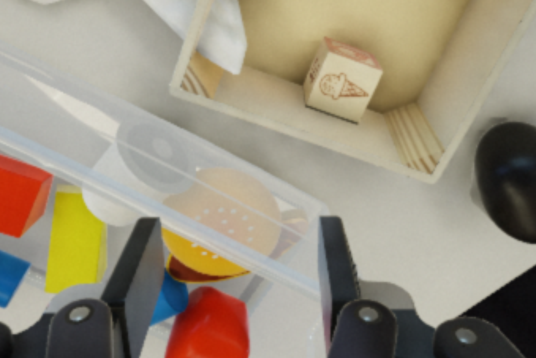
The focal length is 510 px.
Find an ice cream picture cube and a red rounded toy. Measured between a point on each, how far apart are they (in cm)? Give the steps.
Ice cream picture cube: pixel (334, 75), depth ~ 24.9 cm
Red rounded toy: pixel (218, 331), depth ~ 30.1 cm
Gap across the image ~ 16.1 cm
Depth gap = 30.1 - 24.9 = 5.2 cm
Straight-line distance = sqrt(gap across the image**2 + depth gap**2) = sqrt(16.1**2 + 5.2**2) = 16.9 cm
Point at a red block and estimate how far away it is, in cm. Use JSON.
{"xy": [7, 201], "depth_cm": 27.8}
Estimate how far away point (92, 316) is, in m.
0.106
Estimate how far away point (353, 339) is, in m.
0.099
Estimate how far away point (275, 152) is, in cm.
30.4
